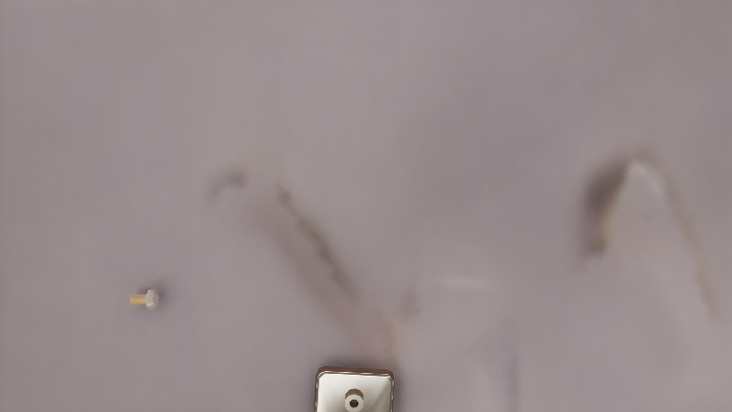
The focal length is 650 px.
Question: Pixel (x=132, y=80) to the single screw at pixel (x=143, y=299), how far? Answer in cm. Roughly is fine. Use a full sentence.
Answer: In the real scene, pixel (x=132, y=80) and the single screw at pixel (x=143, y=299) are separated by 5 centimeters, point to point.

Question: Give the depth of the single screw at pixel (x=143, y=299) relative to the camera. Answer in cm. Roughly is fine. Use a full sentence.
Answer: The single screw at pixel (x=143, y=299) has a depth from the camera of 14 centimeters.

Question: is pixel (x=356, y=53) further away than 6.6 centimeters from cam
Answer: Yes

Question: Please determine how far apart pixel (x=333, y=218) and pixel (x=498, y=310) are. Answer in cm. Roughly is fine. Use a full sentence.
Answer: Measured point to point, pixel (x=333, y=218) and pixel (x=498, y=310) are 4 centimeters apart.

Question: What depth does the camera see pixel (x=258, y=207) at? Answer in cm. Roughly is fine. Use a full sentence.
Answer: The camera's distance to pixel (x=258, y=207) comes out to 14 centimeters.

Question: What depth would a depth sensor at the camera report for pixel (x=132, y=80)? Answer in cm. Roughly is fine. Use a full sentence.
Answer: In camera coordinates, pixel (x=132, y=80) has a depth of 14 centimeters.

Question: how far is it pixel (x=356, y=53) to pixel (x=258, y=207)
Answer in cm. Roughly is fine. Use a full sentence.
Answer: The real-world distance between pixel (x=356, y=53) and pixel (x=258, y=207) is approximately 4 centimeters.

Question: What distance is pixel (x=498, y=310) from the camera at? Answer in cm. Roughly is fine. Use a full sentence.
Answer: The picture puts pixel (x=498, y=310) at a depth of 14 centimeters.

